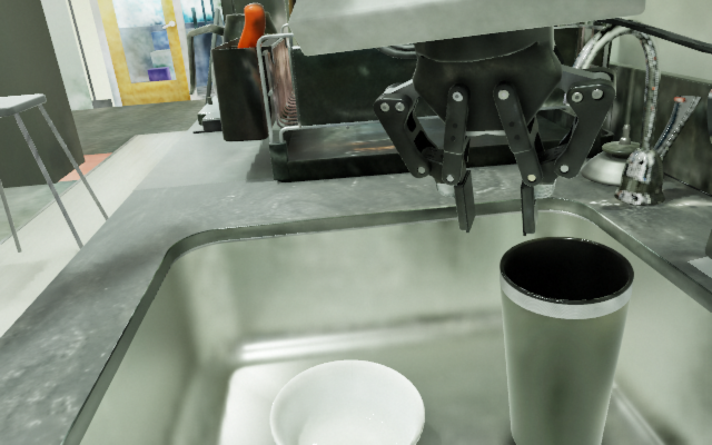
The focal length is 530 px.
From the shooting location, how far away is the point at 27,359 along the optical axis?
336 mm

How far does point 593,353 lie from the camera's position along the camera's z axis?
34.8 centimetres

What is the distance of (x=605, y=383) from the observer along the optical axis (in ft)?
1.21

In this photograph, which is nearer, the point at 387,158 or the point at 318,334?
the point at 318,334

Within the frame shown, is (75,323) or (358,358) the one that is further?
(358,358)

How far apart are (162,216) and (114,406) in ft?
0.85

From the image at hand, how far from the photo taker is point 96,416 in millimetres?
310

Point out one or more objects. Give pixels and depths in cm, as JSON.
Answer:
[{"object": "orange handled utensil", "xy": [250, 39], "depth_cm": 57.7}, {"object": "cup", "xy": [564, 394], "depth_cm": 36.7}]

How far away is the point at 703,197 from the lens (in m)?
0.50

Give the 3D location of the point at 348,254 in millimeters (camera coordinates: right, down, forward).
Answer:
(-7, 32, 541)

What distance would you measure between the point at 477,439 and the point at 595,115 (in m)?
0.29

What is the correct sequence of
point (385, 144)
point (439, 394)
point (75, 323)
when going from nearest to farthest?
point (75, 323) → point (439, 394) → point (385, 144)

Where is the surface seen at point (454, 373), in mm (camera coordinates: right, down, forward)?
(96, 146, 514)

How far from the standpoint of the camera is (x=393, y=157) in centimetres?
62.3

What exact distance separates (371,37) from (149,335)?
0.993 feet

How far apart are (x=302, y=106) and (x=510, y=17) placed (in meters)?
0.42

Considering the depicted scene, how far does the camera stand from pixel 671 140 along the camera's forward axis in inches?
19.50

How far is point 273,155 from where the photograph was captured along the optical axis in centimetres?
61.4
